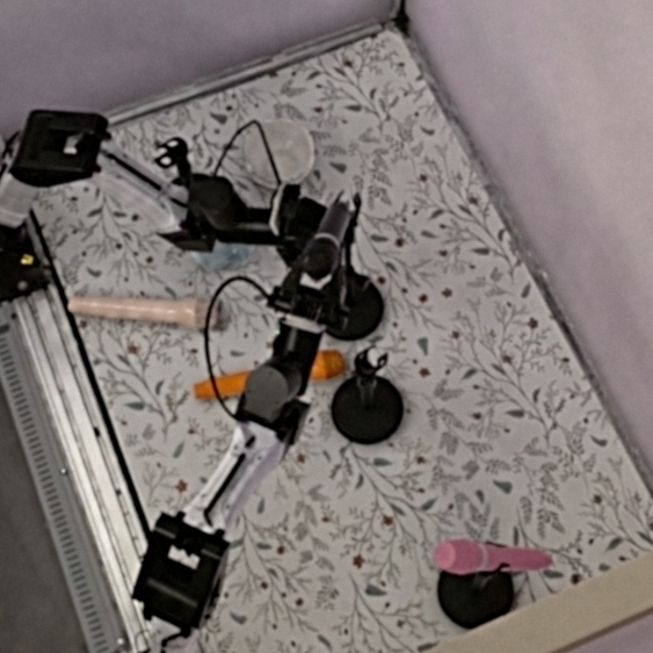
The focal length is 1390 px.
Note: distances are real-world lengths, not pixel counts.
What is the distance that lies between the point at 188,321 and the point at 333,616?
19.97 inches

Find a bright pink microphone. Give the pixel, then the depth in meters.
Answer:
(462, 554), 1.789 meters

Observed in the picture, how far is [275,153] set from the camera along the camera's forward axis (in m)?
2.34

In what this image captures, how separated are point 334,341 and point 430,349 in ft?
0.51

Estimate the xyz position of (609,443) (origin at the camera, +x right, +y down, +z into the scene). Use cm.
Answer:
(43.8, 18.1, 214.4)

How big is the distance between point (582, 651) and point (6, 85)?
4.788 feet

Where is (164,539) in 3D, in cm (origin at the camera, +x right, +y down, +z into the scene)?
(-18.9, 24.8, 164.4)

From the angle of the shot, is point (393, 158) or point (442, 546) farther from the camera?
point (393, 158)

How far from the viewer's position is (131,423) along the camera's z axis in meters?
2.17

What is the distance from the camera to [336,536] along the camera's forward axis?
6.888ft

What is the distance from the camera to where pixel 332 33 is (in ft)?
8.12

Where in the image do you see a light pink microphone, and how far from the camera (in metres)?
(86, 304), 2.216 metres

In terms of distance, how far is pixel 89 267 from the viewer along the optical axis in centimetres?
227.5

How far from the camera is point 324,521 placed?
6.918 feet

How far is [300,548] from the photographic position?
209.4cm

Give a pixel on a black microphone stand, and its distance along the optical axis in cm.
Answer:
(371, 394), 209.3 cm

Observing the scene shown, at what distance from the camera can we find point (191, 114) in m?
2.38

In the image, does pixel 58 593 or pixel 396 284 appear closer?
pixel 58 593

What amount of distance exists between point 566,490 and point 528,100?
1.950ft

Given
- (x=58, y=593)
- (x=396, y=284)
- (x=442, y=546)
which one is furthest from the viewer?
(x=396, y=284)
